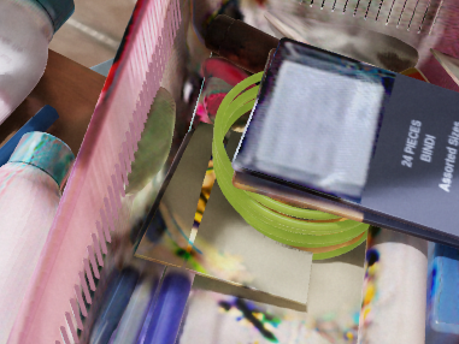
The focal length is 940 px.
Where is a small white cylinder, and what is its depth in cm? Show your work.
Position in the image: (406, 278)
Opposite edges: (360, 311), (425, 317)
Size in pixels = sqrt((425 - 360)^2 + (317 - 311)^2) = 65 px
Real size: about 2.1 cm
Distance = focal length * real size / size in pixels = 940 * 2.1 / 65 = 30.4 cm
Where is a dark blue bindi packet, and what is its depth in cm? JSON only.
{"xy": [299, 128], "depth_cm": 32.9}
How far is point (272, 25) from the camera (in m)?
0.393
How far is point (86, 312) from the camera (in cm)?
28.2
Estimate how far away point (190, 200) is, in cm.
32.8
